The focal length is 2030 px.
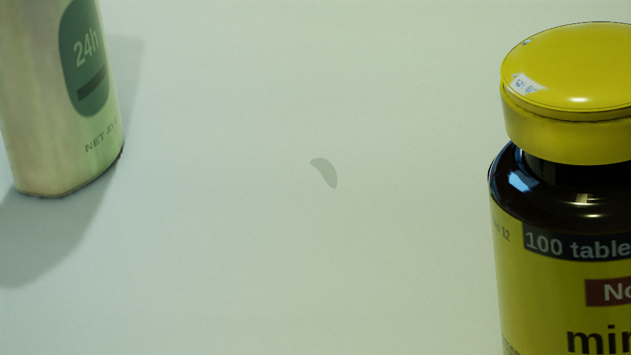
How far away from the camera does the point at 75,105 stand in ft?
2.035

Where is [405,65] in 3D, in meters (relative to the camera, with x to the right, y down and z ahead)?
(0.030, -0.037, 0.676)

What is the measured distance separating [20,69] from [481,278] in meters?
0.152

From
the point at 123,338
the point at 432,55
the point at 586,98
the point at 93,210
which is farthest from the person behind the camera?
the point at 432,55

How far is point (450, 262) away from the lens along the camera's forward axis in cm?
57.6

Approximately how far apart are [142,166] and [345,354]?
12.6 centimetres

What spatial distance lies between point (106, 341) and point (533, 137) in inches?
6.78

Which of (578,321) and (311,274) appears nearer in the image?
(578,321)

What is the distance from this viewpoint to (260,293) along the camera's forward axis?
57.4 cm

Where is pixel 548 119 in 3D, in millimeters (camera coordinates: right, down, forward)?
(50, -12, 434)

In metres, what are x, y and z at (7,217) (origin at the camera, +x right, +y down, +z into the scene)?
(-0.095, 0.012, 0.625)

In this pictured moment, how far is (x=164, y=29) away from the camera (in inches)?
28.31

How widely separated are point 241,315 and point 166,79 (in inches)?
5.69

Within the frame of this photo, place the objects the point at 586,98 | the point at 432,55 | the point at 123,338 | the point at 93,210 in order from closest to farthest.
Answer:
the point at 586,98 < the point at 123,338 < the point at 93,210 < the point at 432,55

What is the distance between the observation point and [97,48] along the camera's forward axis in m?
0.626

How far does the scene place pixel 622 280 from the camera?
0.444 m

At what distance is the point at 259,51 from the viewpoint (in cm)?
69.7

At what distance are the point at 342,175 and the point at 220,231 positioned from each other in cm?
4.4

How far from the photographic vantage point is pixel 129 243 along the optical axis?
0.604 meters

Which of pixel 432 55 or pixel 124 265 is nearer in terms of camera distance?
pixel 124 265

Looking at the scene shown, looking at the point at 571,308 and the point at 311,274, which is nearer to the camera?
the point at 571,308

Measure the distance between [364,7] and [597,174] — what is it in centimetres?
28.5

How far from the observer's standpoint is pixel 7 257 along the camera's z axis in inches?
23.84
